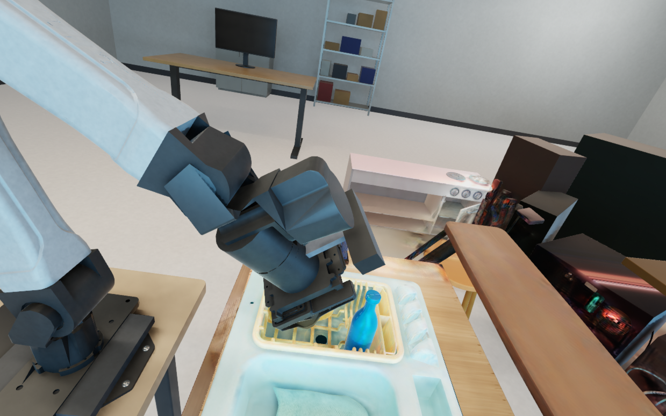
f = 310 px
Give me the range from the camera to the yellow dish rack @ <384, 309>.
17.4 inches.
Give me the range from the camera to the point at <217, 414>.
11.3 inches.
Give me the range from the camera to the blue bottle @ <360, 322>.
14.3 inches.
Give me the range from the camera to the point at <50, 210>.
12.3 inches.
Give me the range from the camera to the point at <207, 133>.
10.4 inches.
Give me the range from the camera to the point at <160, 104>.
9.5 inches.
